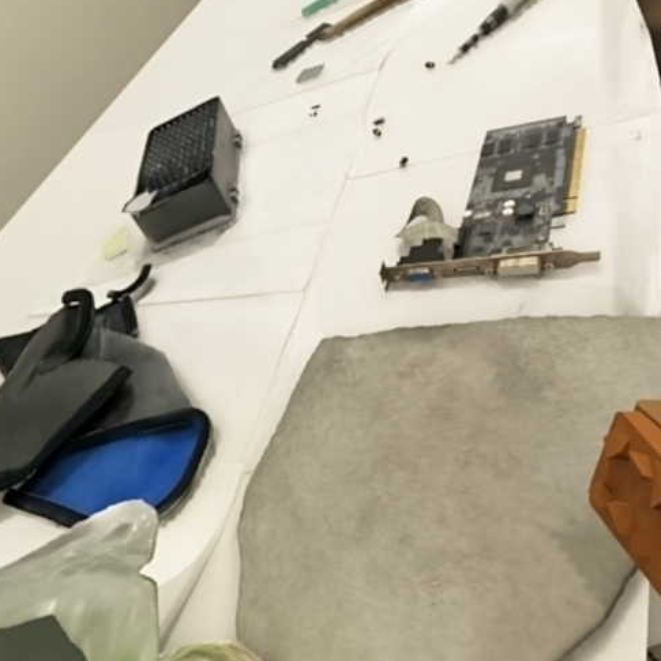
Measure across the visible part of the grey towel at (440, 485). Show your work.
True size ≈ 18.7 cm
Edge pixels: (284, 411), (631, 577)
Size in the image = √((631 - 284)² + (577 - 411)²) = 385 px
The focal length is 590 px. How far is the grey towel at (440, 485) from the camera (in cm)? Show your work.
Distance from the camera = focal length · true size / size in the image = 590 · 18.7 / 385 = 28.7 cm
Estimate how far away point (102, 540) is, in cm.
25.0
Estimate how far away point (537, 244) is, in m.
0.35
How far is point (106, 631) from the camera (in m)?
0.20
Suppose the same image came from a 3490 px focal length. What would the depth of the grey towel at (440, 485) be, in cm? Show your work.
Distance from the camera = focal length · true size / size in the image = 3490 · 18.7 / 385 = 169.5 cm
